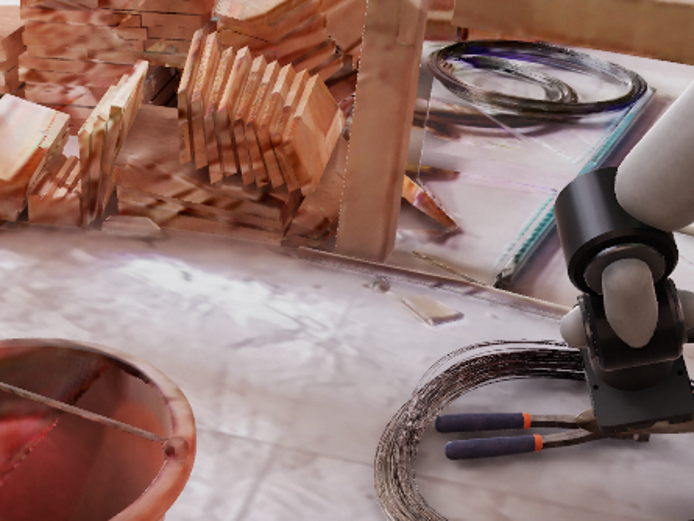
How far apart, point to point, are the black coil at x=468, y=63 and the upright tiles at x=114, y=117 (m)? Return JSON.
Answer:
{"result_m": 0.78}
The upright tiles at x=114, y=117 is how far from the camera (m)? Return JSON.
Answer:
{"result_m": 1.24}
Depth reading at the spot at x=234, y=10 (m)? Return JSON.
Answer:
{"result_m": 1.47}
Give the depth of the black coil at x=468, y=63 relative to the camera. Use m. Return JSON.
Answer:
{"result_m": 1.84}
